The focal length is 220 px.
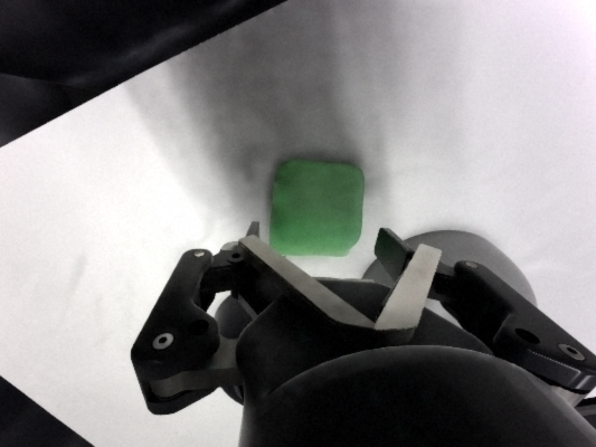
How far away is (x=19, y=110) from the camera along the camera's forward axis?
0.624 metres

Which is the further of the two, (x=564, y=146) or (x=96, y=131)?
(x=564, y=146)

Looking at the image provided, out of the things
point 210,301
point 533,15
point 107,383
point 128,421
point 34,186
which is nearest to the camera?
point 210,301

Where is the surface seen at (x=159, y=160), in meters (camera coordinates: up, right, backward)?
(0.060, -0.132, -0.199)

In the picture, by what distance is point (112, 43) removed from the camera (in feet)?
0.551

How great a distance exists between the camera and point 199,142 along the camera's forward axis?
0.194 metres

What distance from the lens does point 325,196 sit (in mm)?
186

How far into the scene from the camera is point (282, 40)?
0.553 feet

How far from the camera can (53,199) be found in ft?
0.683

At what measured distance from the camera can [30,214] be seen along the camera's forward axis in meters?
0.213

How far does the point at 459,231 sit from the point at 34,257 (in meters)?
0.470

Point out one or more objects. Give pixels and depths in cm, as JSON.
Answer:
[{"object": "green rounded square block", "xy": [298, 226], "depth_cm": 17.7}]

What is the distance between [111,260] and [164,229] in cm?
8.3

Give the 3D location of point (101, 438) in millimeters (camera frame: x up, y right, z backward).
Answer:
(-412, -381, -399)

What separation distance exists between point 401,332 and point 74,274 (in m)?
0.350

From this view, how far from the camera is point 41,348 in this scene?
29.5cm

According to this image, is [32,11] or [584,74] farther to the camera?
[584,74]

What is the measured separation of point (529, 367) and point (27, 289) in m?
0.450
